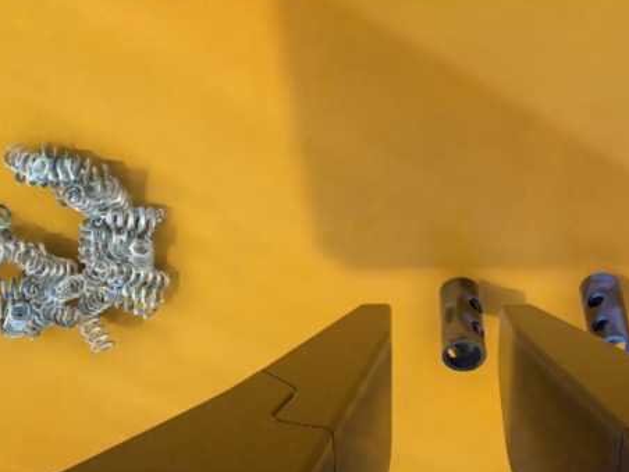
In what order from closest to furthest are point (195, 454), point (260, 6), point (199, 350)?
point (195, 454)
point (260, 6)
point (199, 350)

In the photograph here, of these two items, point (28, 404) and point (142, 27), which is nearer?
point (142, 27)

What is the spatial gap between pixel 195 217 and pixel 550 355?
113mm

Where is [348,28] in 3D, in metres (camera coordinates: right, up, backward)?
(0.006, 0.035, -0.190)

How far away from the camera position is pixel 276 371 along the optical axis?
4.38 inches

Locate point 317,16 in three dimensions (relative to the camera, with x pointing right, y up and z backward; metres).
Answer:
(0.001, 0.037, -0.189)

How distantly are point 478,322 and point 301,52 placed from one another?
0.203 feet

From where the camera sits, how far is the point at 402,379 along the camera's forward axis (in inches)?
9.54

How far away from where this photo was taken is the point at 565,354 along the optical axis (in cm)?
11.6

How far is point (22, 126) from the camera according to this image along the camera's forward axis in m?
0.206

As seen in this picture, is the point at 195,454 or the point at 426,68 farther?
the point at 426,68

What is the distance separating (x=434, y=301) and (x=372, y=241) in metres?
0.020

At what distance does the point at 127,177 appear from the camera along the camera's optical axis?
0.212m

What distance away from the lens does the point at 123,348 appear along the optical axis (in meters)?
0.240

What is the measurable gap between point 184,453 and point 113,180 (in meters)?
0.123

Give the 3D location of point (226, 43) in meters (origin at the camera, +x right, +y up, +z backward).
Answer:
(-0.015, 0.033, -0.193)

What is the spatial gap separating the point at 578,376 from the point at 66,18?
119 millimetres

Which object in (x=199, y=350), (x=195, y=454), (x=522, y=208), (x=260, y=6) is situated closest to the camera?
(x=195, y=454)

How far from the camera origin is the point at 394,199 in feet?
0.696

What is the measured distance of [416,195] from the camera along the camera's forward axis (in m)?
0.211

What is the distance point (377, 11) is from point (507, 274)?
64mm

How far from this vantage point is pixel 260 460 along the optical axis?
85 mm
